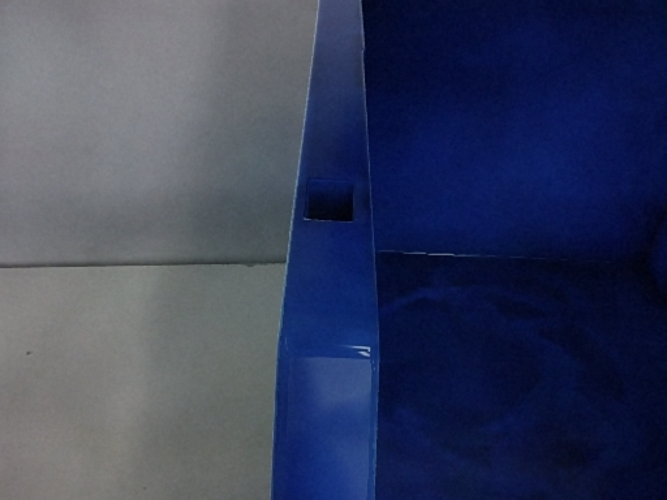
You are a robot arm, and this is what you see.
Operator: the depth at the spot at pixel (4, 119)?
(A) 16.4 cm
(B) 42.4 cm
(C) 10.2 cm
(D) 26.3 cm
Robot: B
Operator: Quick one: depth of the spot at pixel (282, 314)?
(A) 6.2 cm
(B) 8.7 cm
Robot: B
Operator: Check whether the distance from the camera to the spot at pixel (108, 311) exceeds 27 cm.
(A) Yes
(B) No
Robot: A
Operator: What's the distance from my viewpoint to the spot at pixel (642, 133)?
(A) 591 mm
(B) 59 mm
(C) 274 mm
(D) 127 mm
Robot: C
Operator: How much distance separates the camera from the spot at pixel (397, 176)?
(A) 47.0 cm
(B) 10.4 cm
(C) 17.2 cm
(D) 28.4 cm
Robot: D
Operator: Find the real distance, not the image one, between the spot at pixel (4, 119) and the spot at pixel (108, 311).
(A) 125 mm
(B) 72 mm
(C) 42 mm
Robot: A
